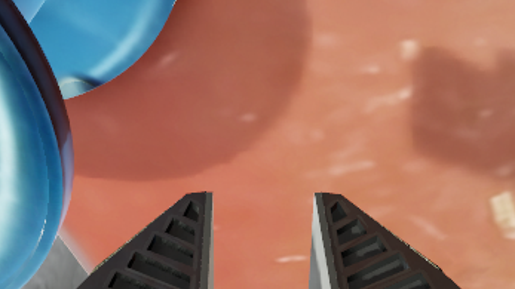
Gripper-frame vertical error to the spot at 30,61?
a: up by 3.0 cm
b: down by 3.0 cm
a
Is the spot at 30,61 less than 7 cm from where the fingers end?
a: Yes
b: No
a
